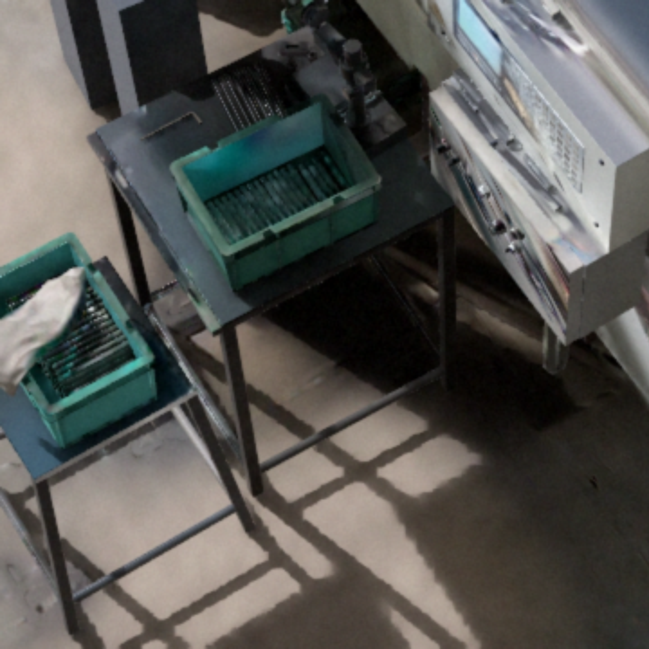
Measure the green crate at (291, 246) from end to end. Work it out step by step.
True span ≈ 32.2 cm
Endpoints: (196, 231), (363, 149)
Apparent span = √((363 - 196)² + (231 - 149)²) = 186 px
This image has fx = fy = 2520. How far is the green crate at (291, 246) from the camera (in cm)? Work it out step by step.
Distance = focal length · true span / apparent span = 2520 · 32.2 / 186 = 436.3 cm
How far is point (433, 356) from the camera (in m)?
4.99
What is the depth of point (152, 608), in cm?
471.3
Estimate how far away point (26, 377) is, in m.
4.16
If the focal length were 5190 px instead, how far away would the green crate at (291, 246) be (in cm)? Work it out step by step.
Distance = focal length · true span / apparent span = 5190 · 32.2 / 186 = 898.5 cm
